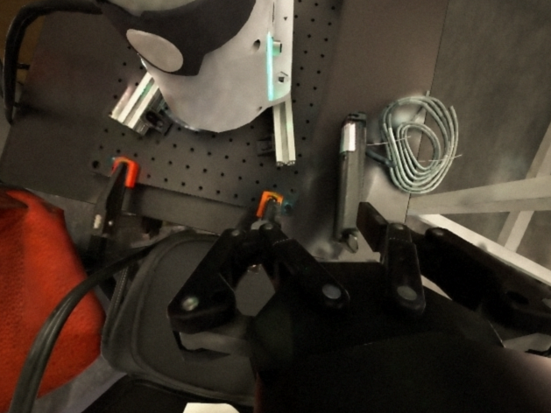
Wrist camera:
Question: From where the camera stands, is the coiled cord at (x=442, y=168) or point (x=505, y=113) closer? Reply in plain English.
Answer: Comparing how far the coiled cord at (x=442, y=168) and point (x=505, y=113) are from the camera, the nearer is the coiled cord at (x=442, y=168).

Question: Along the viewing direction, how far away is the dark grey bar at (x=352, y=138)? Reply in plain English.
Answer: In this image, the depth of the dark grey bar at (x=352, y=138) is roughly 279 mm.

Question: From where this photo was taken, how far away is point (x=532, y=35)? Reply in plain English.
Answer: Point (x=532, y=35) is at a depth of 1113 mm.

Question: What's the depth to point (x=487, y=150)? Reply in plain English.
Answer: From the viewpoint of this photo, point (x=487, y=150) is 1075 mm away.

